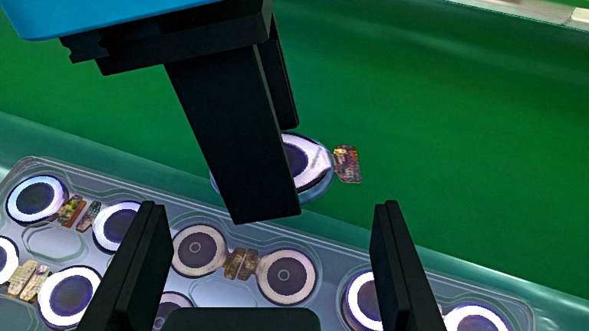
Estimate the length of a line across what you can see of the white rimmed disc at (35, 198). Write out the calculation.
Real span ≈ 5.7 cm
Opposite edges: (6, 198), (81, 200)
Span in pixels = √((81 - 6)² + (200 - 198)²) = 75 px
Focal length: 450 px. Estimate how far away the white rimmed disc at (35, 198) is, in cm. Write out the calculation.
Distance from the camera = focal length · real span / span in pixels = 450 · 5.7 / 75 = 34.2 cm
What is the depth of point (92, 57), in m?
0.079
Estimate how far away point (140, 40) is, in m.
0.093
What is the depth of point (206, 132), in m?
0.131
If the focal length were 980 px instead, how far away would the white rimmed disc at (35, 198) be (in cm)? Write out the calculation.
Distance from the camera = focal length · real span / span in pixels = 980 · 5.7 / 75 = 74.5 cm
